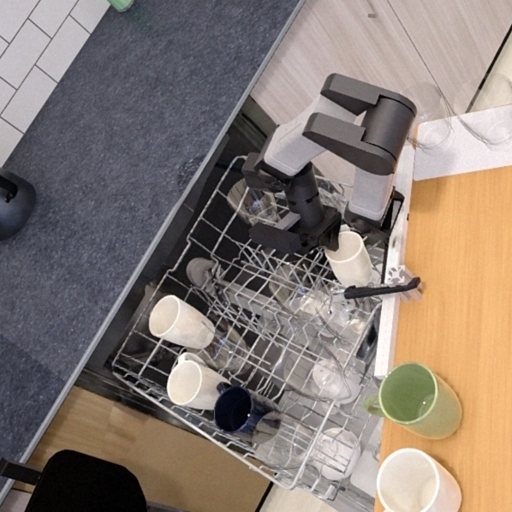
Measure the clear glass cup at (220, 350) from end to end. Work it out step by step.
Actual span ≈ 13.4 cm
Opposite edges: (194, 324), (243, 373)
Apparent span = √((243 - 194)² + (373 - 324)²) = 69 px
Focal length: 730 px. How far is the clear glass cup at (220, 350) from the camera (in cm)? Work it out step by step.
Distance = focal length × actual span / apparent span = 730 × 13.4 / 69 = 141.8 cm
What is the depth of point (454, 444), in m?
0.99
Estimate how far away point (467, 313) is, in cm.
106.8
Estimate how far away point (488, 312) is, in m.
1.05
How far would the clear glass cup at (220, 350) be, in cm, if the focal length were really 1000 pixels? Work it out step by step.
Distance = focal length × actual span / apparent span = 1000 × 13.4 / 69 = 194.2 cm
